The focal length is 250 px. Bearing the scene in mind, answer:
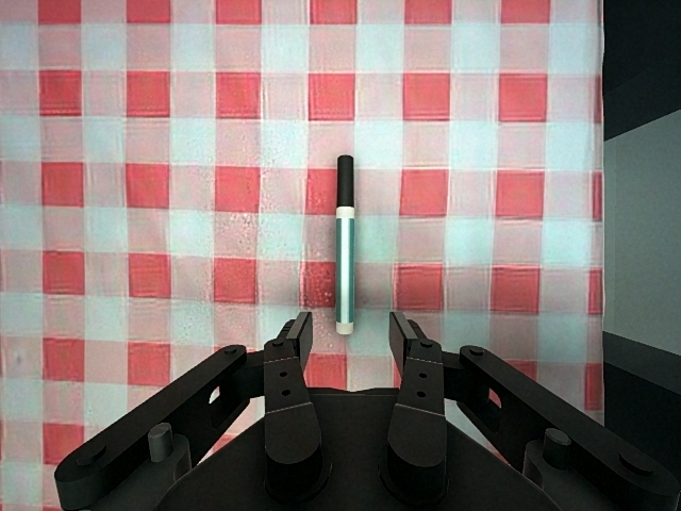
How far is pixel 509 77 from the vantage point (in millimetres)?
214

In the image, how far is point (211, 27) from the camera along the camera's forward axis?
222mm

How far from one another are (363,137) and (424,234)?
9.9cm

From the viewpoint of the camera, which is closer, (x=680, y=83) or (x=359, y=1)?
(x=359, y=1)

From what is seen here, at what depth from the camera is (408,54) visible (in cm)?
21.6

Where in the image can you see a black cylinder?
(345, 182)

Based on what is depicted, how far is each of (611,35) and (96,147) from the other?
62.7cm

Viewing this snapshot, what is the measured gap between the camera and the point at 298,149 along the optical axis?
22.1cm

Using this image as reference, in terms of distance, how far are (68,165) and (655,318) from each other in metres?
1.498

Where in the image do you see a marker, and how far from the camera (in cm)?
(343, 230), 20.7 cm

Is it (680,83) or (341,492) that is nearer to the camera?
(341,492)

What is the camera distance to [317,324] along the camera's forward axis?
0.224 metres

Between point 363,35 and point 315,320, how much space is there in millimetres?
251

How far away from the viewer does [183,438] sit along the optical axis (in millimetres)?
72

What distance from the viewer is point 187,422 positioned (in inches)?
3.05

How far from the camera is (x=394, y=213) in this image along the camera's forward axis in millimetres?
220

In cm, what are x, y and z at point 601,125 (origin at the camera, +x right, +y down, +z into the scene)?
(22.0, -11.0, 21.2)

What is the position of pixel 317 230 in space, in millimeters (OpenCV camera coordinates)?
(-20, -22, 222)
